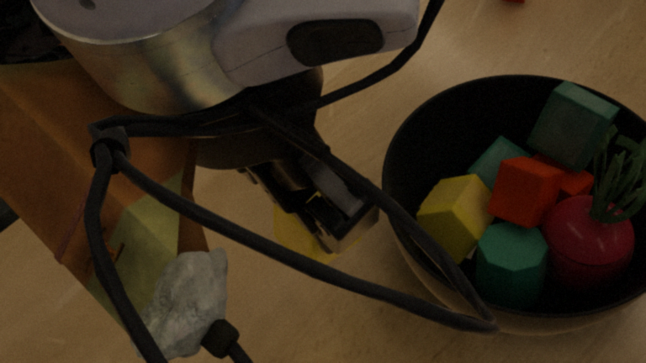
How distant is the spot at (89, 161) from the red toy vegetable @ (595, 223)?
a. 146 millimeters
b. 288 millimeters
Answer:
b. 288 millimeters
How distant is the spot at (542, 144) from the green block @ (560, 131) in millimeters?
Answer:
15 millimeters
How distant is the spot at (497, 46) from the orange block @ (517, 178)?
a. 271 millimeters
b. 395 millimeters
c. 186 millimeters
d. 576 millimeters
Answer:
c. 186 millimeters
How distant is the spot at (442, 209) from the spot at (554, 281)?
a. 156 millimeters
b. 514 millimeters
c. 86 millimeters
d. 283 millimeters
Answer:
c. 86 millimeters
